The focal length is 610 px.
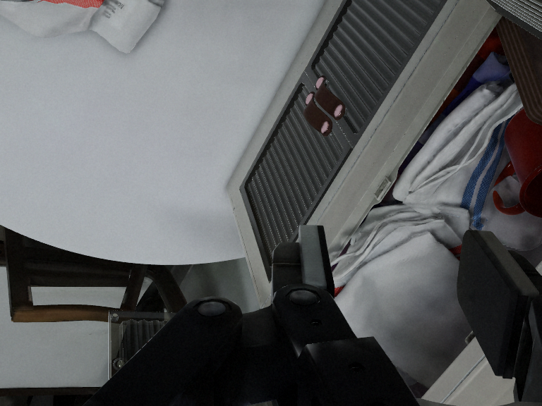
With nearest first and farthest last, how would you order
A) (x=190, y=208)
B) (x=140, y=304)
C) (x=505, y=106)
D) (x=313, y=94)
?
1. (x=505, y=106)
2. (x=313, y=94)
3. (x=190, y=208)
4. (x=140, y=304)

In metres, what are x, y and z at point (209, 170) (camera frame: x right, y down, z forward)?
(-0.092, -0.049, 0.922)

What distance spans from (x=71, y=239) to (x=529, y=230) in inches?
25.72

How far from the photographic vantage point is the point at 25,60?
2.533 ft

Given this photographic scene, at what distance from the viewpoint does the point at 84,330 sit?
1580 mm

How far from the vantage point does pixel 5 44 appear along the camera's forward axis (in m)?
0.76

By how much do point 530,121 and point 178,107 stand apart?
1.545 ft

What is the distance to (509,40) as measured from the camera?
505mm

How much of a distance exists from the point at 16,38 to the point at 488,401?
26.12 inches

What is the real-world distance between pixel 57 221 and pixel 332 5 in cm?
50.5

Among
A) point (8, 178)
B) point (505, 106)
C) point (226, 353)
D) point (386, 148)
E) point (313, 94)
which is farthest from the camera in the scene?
point (8, 178)

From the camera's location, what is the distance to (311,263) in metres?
0.14

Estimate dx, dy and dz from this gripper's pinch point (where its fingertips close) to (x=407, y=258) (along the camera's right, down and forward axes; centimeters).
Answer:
(10.9, 4.1, 46.2)

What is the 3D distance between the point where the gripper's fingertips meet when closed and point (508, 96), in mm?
411

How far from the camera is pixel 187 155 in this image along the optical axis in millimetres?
899

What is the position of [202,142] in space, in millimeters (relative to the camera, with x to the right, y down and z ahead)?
(-100, -88, 892)

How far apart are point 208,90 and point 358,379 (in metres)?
0.78

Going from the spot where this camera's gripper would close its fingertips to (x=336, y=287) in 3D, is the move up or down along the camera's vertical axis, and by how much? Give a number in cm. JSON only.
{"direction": "down", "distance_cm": 7.5}

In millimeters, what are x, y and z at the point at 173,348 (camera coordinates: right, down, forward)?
(-17, 25, 106)

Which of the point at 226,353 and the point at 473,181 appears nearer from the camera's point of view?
the point at 226,353

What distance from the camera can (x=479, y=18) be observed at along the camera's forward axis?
0.52 metres

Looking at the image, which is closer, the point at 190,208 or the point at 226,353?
the point at 226,353

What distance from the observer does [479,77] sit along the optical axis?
551 mm

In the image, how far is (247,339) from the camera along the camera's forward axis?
119 millimetres

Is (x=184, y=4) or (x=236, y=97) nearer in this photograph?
(x=184, y=4)

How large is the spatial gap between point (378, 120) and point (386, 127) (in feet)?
0.06

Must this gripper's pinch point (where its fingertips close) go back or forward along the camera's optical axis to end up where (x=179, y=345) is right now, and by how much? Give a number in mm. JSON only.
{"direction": "back", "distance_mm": 64}
